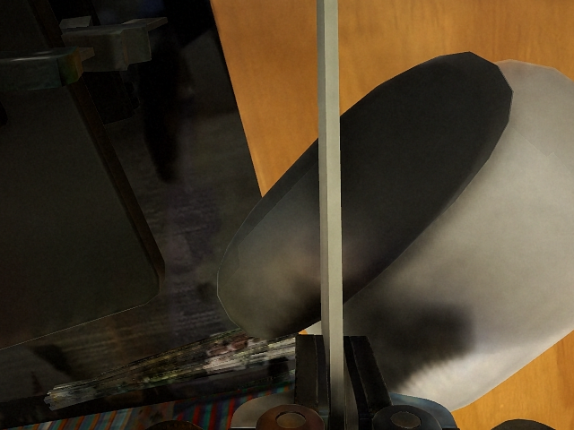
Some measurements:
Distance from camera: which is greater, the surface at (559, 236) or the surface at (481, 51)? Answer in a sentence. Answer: The surface at (481, 51) is more distant.
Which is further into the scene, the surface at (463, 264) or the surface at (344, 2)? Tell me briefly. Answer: The surface at (344, 2), I'd say.
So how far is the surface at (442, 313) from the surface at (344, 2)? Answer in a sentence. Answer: My estimate is 0.245 m.
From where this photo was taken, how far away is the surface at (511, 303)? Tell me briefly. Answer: Approximately 0.145 m.
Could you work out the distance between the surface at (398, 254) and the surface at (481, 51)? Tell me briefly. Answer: Looks like 0.249 m.
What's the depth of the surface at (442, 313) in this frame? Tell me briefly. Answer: Depth: 0.151 m.
